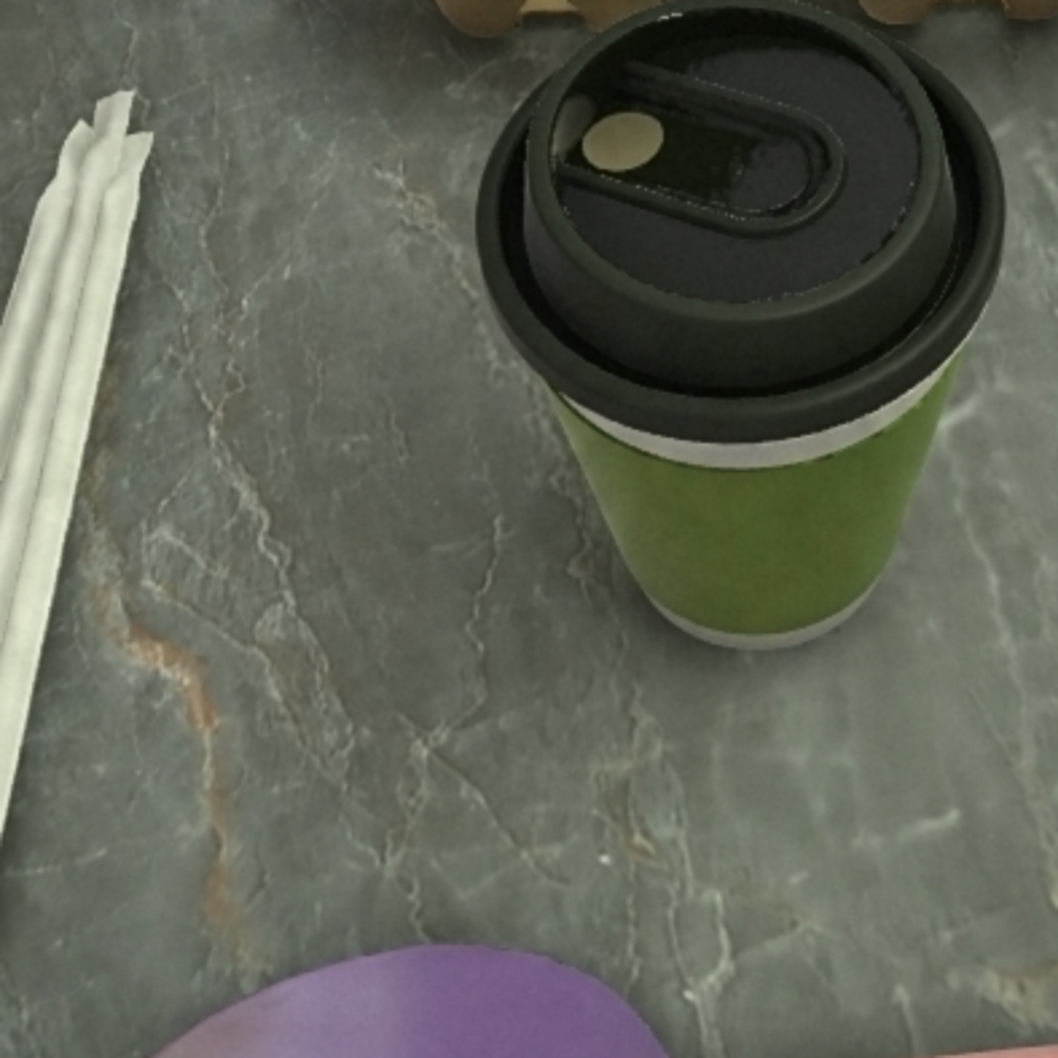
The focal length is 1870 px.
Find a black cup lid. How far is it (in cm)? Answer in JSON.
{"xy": [753, 234], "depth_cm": 30.3}
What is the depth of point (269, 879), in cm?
39.3
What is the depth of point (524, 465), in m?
0.44
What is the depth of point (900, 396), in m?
0.30
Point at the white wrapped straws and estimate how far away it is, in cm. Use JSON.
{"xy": [41, 404], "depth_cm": 44.4}
